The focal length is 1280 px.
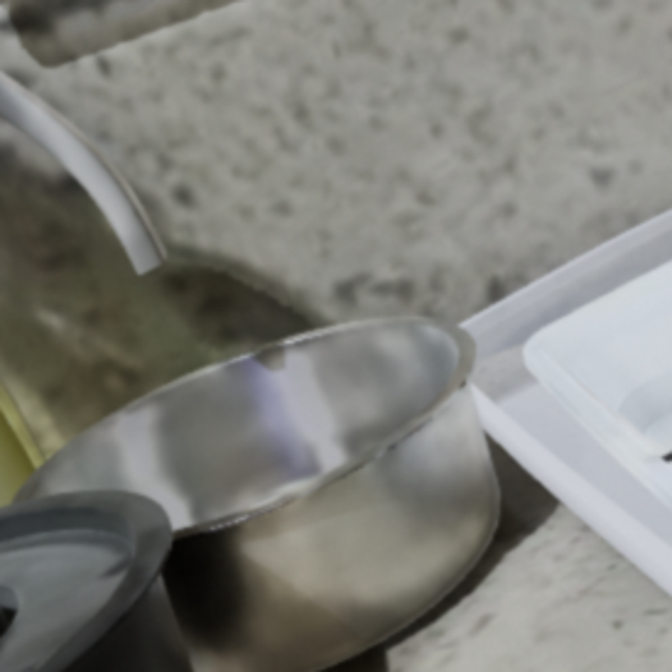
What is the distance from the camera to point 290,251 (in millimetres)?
394

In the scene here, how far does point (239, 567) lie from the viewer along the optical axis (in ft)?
0.814

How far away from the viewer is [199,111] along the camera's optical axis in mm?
382

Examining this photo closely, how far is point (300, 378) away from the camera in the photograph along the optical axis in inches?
13.51

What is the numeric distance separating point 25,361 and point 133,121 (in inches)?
3.05

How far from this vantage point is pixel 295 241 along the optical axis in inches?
15.50

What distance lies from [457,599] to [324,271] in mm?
151

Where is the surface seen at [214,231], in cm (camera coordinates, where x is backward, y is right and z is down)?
(-39.0, -3.5, -3.1)

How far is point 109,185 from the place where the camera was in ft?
0.991

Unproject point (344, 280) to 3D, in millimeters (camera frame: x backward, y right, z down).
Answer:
(-398, 3, -17)

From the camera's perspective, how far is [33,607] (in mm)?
216

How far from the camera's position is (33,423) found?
1.297 feet

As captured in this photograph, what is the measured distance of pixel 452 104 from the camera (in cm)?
39.1

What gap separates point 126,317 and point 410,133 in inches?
4.00

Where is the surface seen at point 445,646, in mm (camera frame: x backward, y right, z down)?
(-254, 22, 62)
